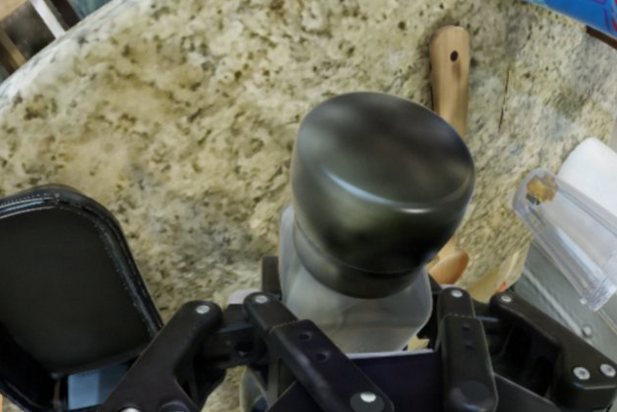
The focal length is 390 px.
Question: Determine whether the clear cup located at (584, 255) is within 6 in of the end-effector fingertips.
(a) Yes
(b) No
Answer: b

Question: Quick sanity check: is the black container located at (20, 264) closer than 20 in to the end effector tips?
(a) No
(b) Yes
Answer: b

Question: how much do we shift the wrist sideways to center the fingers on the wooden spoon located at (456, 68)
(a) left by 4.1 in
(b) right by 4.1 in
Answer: b

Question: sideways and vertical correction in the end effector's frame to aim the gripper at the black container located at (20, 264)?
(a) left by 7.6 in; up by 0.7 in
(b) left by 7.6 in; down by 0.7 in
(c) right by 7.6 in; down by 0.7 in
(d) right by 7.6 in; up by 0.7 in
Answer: b

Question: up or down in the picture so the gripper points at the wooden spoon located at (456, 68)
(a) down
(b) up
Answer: b

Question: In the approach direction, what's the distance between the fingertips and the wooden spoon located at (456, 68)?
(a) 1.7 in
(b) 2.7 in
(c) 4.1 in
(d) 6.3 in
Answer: c

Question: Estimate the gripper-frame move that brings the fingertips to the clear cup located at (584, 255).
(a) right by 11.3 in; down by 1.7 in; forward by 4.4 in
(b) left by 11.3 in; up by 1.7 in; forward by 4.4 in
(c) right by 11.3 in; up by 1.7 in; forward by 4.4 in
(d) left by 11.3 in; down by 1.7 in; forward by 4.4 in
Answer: a

